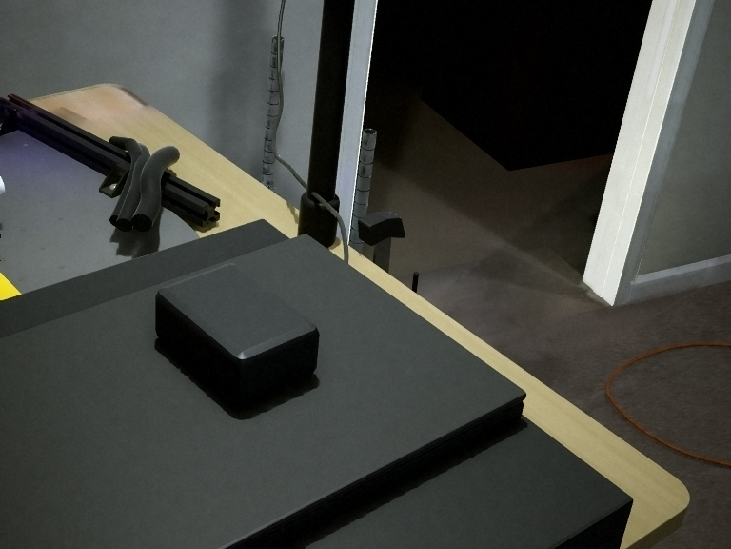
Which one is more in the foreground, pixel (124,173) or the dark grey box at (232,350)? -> dark grey box at (232,350)
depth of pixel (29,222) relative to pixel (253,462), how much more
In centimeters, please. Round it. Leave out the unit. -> 42
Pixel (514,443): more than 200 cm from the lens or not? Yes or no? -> No
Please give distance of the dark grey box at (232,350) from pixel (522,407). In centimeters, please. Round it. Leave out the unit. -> 22
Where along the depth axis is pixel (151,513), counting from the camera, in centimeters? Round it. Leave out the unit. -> 70
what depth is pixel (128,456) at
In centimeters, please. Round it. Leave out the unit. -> 74
